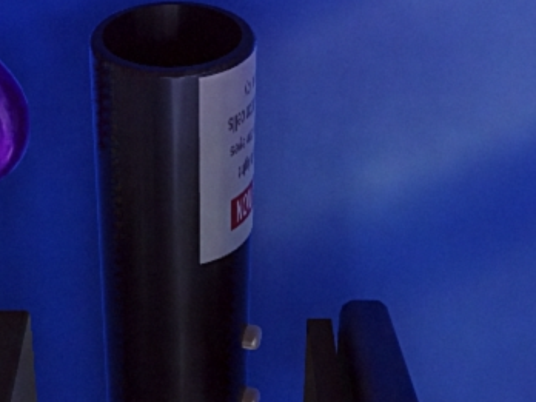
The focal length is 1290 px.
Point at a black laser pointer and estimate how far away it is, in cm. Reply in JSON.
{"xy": [162, 90], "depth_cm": 9.5}
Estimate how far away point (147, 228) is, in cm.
10.2
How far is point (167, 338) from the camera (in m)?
0.11
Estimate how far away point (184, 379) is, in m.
0.11
